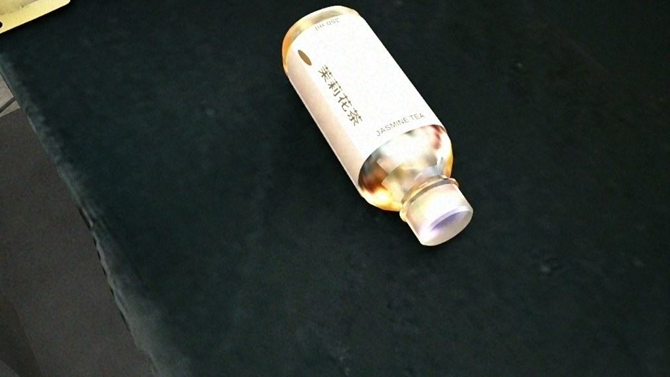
Checking: how far is the drink bottle at column 381, row 166 from my camera right now?
Options: 0.236 m | 0.454 m
0.454 m
Which is closest to the camera between point column 442, row 137 and point column 3, row 266?
Options: point column 3, row 266 | point column 442, row 137
point column 442, row 137
Compute the depth of point column 24, row 196 in camera coordinates.
Options: 1.783 m | 0.769 m | 1.171 m
1.171 m
What is the depth value of point column 352, row 94?
Options: 0.473 m | 3.612 m | 0.931 m | 1.834 m
0.473 m
